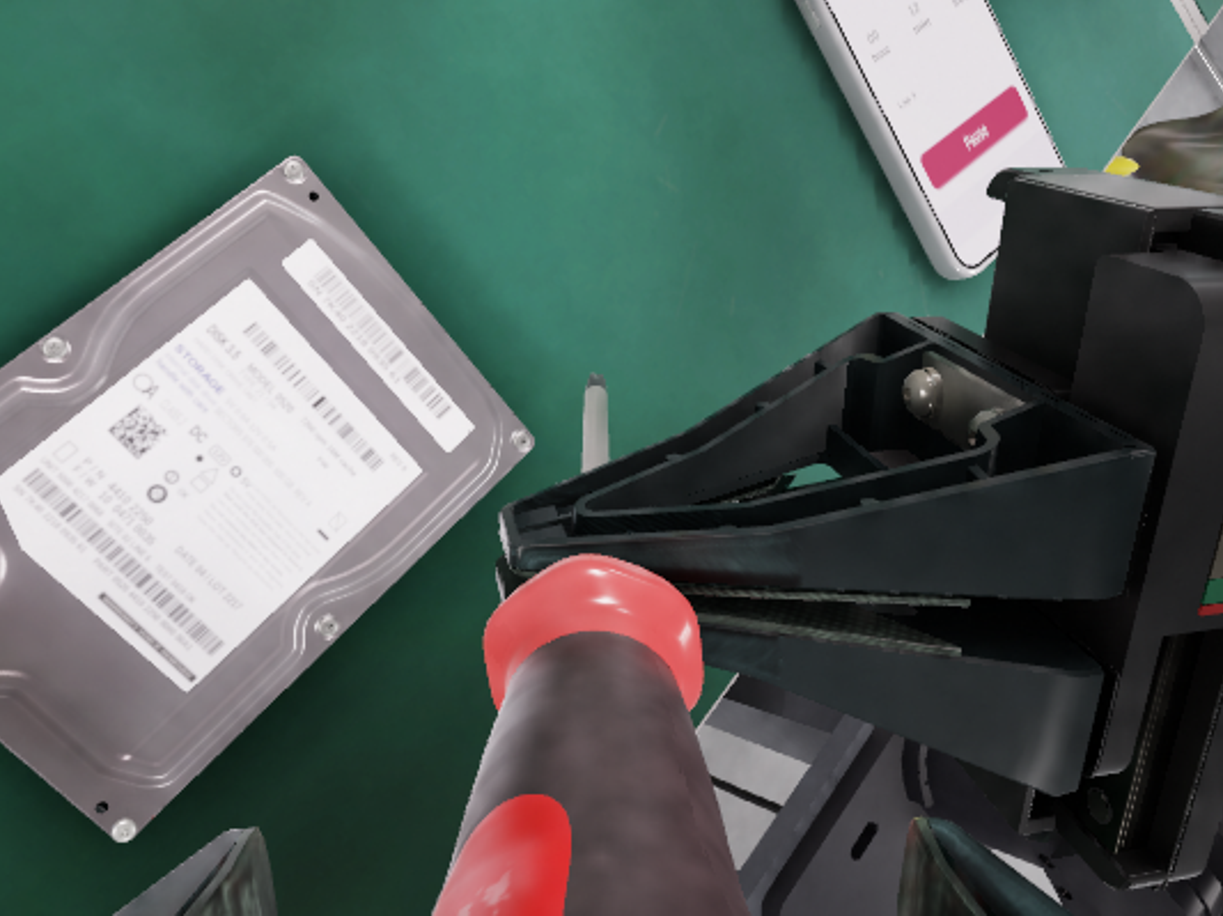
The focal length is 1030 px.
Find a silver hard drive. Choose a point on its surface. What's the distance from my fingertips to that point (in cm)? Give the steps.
Where the fingertips would meet: at (581, 888), depth ≈ 9.3 cm
Silver hard drive: at (322, 400), depth ≈ 26.8 cm
Forward = object depth - fingertip depth = 26.8 - 9.3 = 17.5 cm
Right of the fingertips ≈ -7.4 cm
Down from the fingertips ≈ -5.4 cm
Distance = √(forward² + right² + down²) = √(17.5² + (-7.4)² + (-5.4)²) = 19.8 cm
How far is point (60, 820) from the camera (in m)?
0.261
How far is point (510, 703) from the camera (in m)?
0.105
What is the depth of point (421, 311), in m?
0.282
